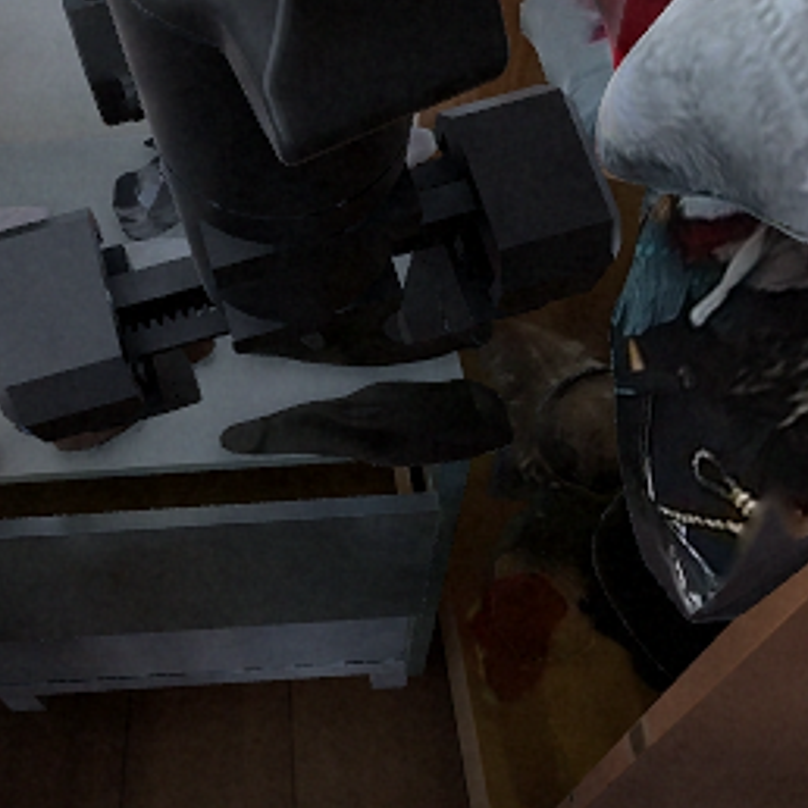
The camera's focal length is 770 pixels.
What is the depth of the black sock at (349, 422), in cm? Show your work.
Physical span ≈ 15.2 cm
Edges: (245, 422), (509, 422)
Apparent span = 509 - 245 = 264 px
Depth = focal length · physical span / apparent span = 770 · 15.2 / 264 = 44.3 cm
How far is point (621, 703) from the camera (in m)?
0.69
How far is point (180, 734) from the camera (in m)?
0.77
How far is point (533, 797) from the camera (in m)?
0.64
